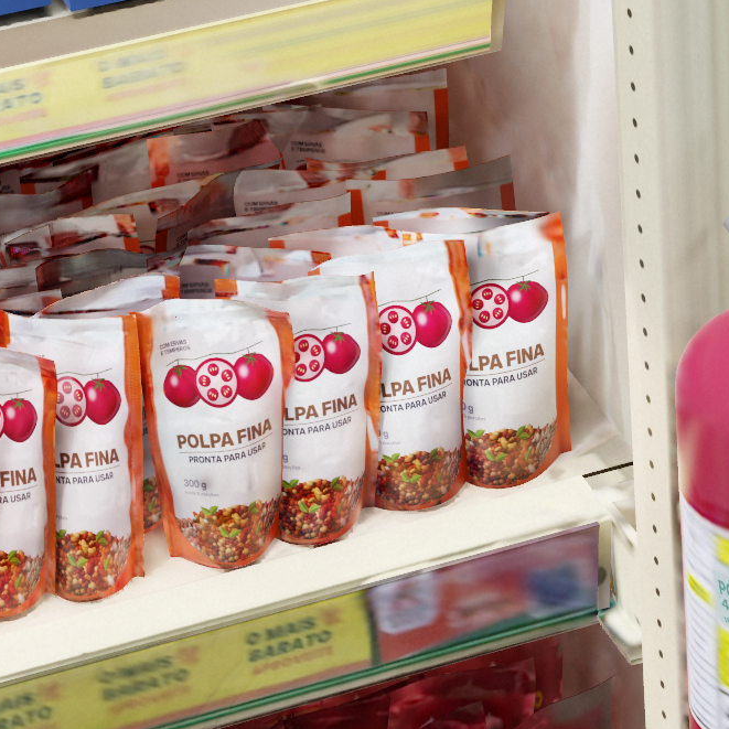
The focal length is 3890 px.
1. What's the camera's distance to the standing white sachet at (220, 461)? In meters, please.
The camera is 2.45 m from the standing white sachet at (220, 461).
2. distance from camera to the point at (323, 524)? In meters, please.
About 2.49 m from the camera.
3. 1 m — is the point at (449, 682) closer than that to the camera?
no
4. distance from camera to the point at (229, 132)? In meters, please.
Its depth is about 2.63 m.
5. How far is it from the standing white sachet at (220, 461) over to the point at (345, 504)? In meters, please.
Around 0.09 m, point to point.
